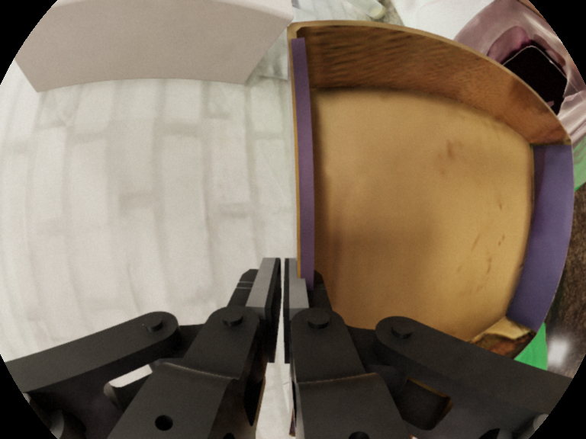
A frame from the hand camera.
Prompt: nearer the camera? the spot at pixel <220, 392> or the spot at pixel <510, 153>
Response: Looks like the spot at pixel <220, 392>.

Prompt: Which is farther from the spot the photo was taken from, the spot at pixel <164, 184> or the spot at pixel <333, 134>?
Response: It would be the spot at pixel <164, 184>.

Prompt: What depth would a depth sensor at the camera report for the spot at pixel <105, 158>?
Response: 17.4 cm.

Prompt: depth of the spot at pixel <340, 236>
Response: That's 11.8 cm.

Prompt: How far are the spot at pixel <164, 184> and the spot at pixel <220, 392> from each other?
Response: The distance is about 23.8 cm.

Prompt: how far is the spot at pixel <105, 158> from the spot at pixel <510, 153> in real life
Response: ~39.2 cm

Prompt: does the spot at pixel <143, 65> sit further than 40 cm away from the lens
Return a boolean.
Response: False

